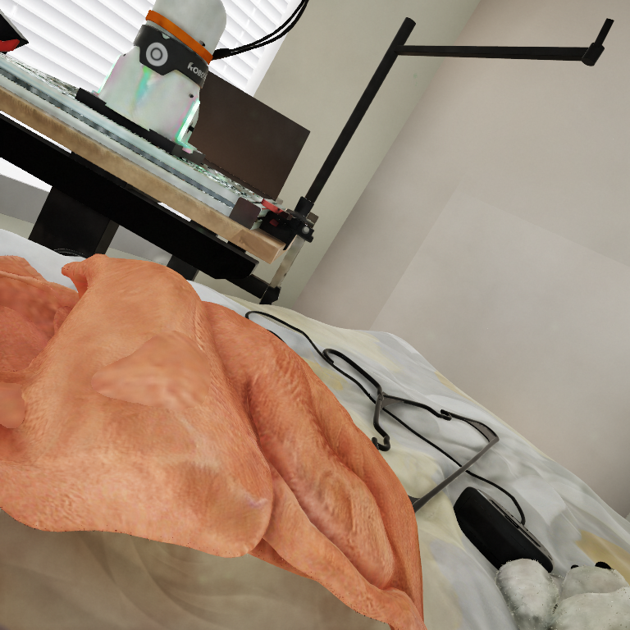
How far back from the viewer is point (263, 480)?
0.236 m

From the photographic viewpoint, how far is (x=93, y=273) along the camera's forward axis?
336 mm

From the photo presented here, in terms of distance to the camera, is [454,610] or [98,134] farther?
[98,134]

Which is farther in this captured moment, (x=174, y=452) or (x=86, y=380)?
(x=86, y=380)

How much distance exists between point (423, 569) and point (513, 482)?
1.047 ft

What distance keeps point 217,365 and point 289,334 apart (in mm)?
411

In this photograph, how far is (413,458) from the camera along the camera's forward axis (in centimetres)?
53.6

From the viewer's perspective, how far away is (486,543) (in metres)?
0.491

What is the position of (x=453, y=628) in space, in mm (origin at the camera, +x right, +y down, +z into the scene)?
(93, 212, 347)

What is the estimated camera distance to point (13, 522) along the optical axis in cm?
29.7

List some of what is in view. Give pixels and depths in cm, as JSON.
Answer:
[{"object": "black hanger", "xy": [385, 398], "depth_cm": 65.1}, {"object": "orange cloth", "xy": [224, 458], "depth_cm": 22.6}]

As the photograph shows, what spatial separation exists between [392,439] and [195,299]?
0.354 m

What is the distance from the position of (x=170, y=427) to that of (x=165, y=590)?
196mm

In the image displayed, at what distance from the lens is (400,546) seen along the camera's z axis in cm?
31.3

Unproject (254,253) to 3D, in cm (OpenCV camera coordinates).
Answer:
(-9.4, -9.6, 79.9)

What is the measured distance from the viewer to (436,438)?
661 millimetres

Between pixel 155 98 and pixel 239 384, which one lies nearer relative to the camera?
pixel 239 384

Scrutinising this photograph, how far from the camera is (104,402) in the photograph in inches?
9.14
